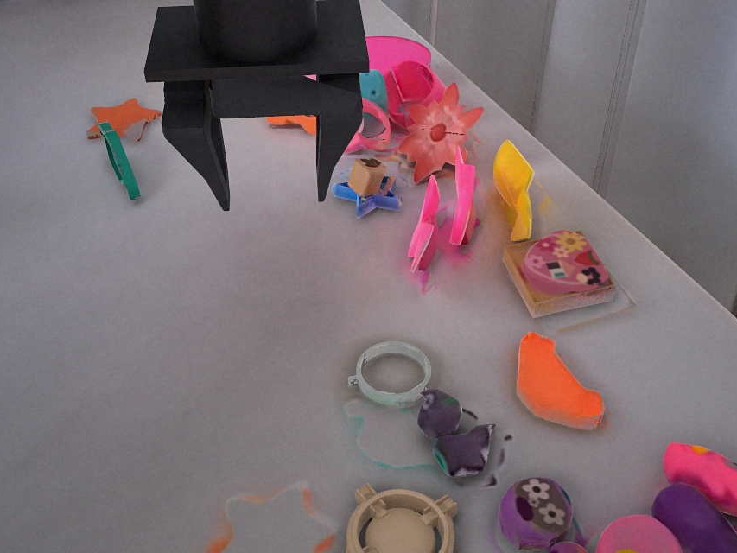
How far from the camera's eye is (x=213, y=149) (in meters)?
0.437

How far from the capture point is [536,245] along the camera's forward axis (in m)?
0.548

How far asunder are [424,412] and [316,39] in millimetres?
192

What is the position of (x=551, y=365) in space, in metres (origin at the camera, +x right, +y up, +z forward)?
(0.102, -0.050, 0.486)

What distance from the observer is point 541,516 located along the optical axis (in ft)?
1.342

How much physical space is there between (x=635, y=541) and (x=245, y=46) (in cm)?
28.5

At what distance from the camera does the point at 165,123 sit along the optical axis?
1.356 feet

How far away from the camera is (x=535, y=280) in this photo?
531mm

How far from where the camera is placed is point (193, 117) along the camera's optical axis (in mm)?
417

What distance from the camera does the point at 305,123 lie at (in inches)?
26.53

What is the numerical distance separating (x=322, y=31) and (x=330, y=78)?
0.023m

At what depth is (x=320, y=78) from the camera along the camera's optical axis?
0.429 meters

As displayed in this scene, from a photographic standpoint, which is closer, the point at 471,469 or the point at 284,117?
the point at 471,469

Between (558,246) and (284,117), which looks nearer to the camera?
(558,246)

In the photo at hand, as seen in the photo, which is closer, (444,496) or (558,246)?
(444,496)

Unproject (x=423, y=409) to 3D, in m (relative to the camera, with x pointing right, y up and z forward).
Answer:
(0.028, -0.068, 0.444)

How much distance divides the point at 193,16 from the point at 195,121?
57 millimetres
